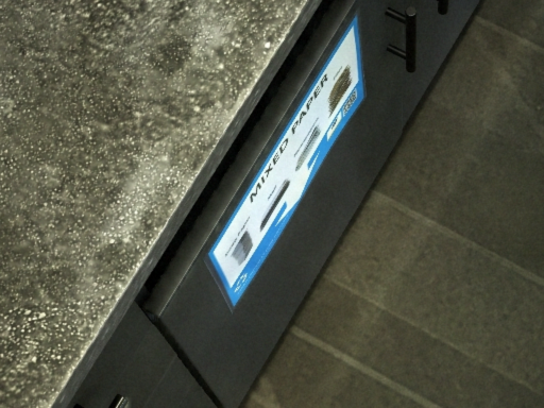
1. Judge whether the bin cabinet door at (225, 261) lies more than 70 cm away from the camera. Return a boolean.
true
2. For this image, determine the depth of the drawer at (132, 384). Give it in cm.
128 cm
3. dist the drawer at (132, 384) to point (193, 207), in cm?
18 cm
